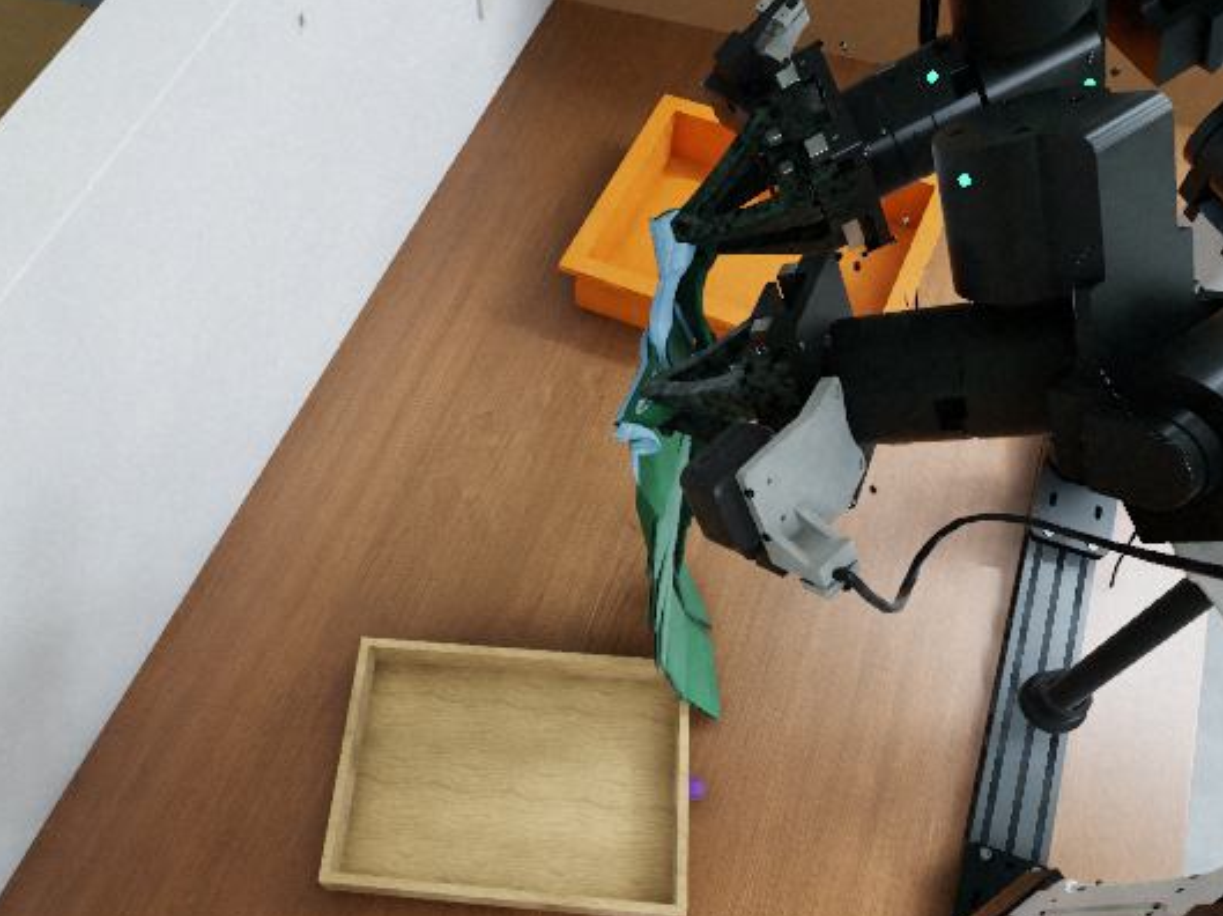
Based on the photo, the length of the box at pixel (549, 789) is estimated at 307 mm.
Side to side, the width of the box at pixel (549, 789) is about 215 mm.
